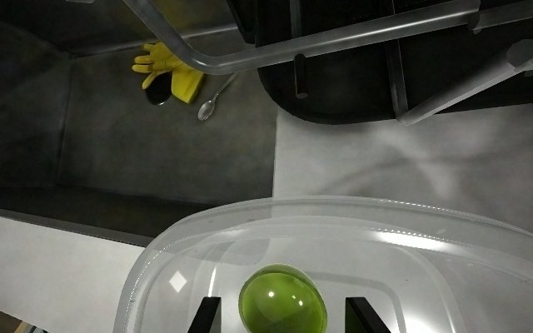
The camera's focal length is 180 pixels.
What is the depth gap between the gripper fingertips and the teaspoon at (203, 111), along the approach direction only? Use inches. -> 13.4 in.
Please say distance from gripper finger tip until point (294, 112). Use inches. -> 3.8 in.
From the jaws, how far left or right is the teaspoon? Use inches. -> Left by 5.9 in.
